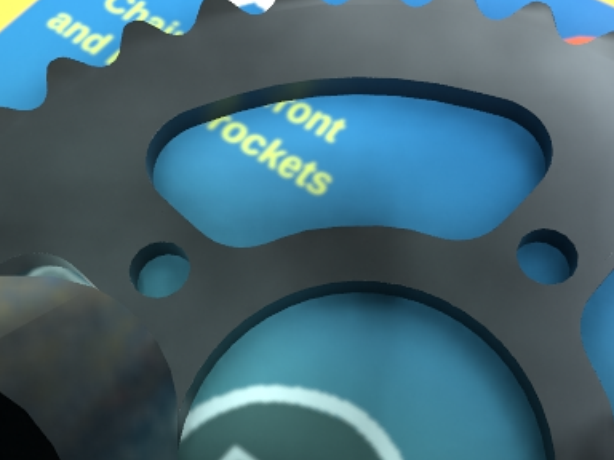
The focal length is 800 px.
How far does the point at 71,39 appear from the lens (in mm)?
165

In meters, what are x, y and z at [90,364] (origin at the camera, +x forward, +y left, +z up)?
(0.027, 0.007, -0.005)

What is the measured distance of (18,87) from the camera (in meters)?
0.161

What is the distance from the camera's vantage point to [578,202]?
138 mm

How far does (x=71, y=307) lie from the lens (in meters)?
0.031

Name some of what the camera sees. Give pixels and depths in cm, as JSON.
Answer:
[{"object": "black sprocket", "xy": [26, 205], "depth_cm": 14.3}]

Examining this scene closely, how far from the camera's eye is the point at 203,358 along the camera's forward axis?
0.424ft

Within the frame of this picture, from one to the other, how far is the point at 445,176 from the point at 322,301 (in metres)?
0.033

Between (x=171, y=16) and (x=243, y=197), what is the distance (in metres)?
0.045

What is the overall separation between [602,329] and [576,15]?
6.7 cm

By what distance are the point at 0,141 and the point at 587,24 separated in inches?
4.58

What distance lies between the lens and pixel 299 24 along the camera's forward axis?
15.7 cm

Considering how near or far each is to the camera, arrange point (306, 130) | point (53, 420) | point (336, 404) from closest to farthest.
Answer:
point (53, 420) < point (336, 404) < point (306, 130)

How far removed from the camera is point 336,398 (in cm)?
13.1

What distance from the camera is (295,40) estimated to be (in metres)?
0.155

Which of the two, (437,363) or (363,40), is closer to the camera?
(437,363)

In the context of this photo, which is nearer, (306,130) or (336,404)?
(336,404)

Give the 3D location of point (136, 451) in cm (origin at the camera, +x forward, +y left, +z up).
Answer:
(2.8, 0.6, -0.8)
